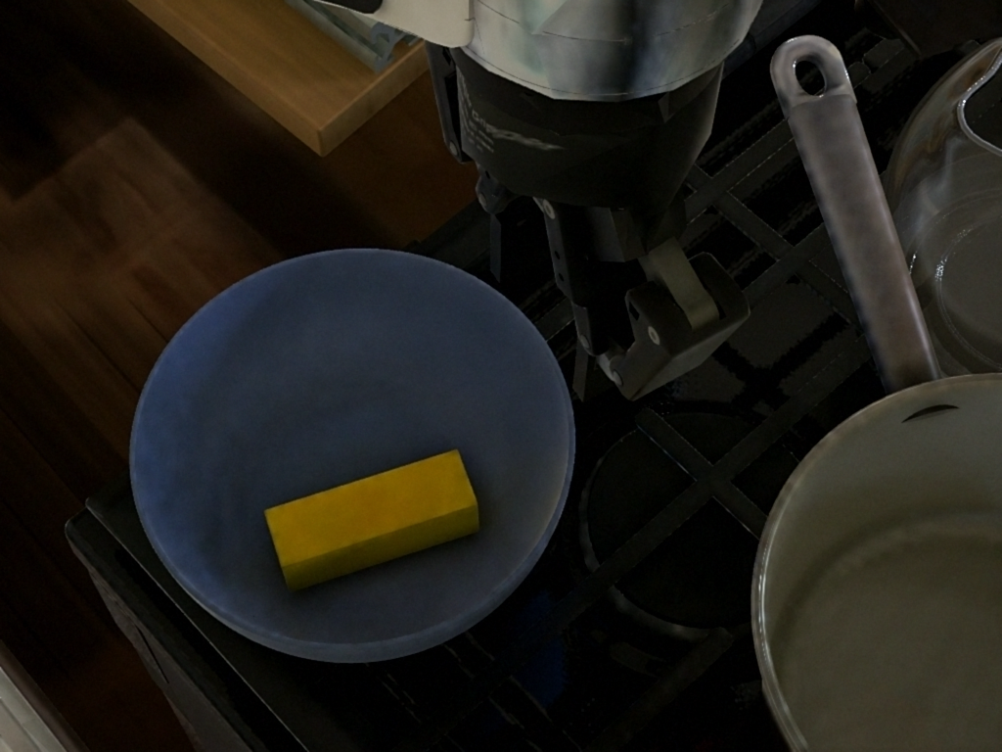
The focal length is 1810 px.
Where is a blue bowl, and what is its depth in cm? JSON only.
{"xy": [270, 357], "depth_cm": 75.8}
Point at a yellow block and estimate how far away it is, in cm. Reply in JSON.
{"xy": [352, 516], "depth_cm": 71.7}
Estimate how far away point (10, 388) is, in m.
1.846
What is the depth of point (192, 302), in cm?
189.1
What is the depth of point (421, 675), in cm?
76.4
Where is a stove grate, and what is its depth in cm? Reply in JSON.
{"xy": [308, 705], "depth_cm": 71.1}
